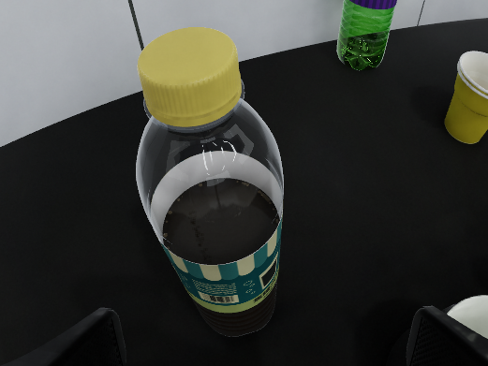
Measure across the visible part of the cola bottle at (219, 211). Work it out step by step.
Actual size: about 5.3 cm
Edges: (151, 226), (282, 198)
Size in the image = sqrt((282 - 151)^2 + (226 - 198)^2) = 134 px
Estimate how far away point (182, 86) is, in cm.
10.0
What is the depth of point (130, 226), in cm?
35.5
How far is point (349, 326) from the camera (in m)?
0.305
